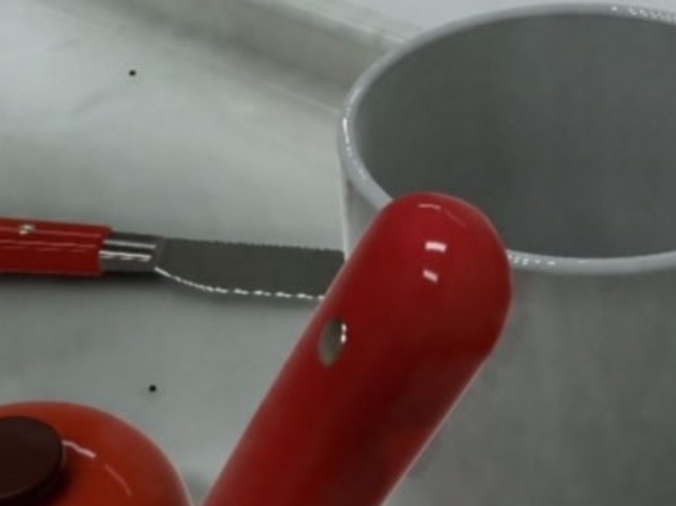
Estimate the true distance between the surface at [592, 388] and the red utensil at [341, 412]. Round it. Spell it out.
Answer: Ten centimetres.
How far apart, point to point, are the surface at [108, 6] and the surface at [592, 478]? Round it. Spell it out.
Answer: Thirty centimetres.
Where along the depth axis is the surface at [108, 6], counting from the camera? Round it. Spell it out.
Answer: Forty-nine centimetres.
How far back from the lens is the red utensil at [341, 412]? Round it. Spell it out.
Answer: Thirteen centimetres.
